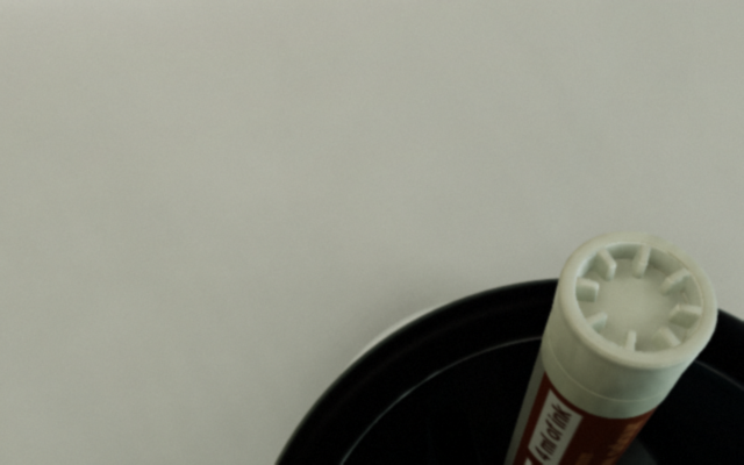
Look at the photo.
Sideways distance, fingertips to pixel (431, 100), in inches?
0.6in left, approximately.
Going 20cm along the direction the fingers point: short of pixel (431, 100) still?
No
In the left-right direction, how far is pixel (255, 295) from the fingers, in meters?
Something like 0.061m left.
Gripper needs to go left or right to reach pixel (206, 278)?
Left, as far as I can tell.
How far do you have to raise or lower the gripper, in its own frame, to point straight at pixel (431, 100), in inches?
It's 2.5in up in the gripper's frame.
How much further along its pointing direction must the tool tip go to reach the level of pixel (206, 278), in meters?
0.064m or so.
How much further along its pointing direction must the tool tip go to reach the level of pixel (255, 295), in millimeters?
Around 62mm forward.
